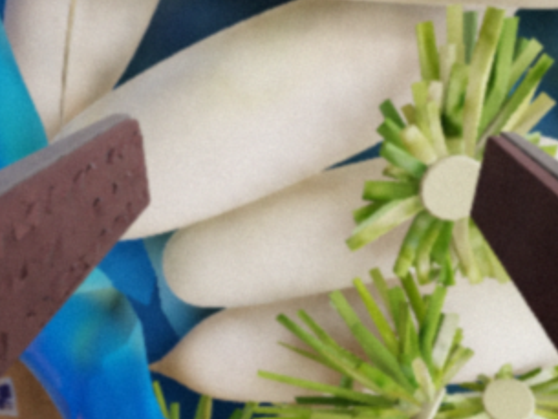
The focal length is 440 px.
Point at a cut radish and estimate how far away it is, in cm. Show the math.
Location: (447, 110)
Edge pixels: (415, 273), (508, 16)
Size in the image = √((508 - 415)² + (273 - 16)²) = 273 px
Physical size ≈ 8.8 cm
Depth = focal length · physical size / size in the image = 440 · 8.8 / 273 = 14.2 cm
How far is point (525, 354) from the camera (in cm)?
20.2
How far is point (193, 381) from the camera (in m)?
0.229
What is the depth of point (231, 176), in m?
0.175
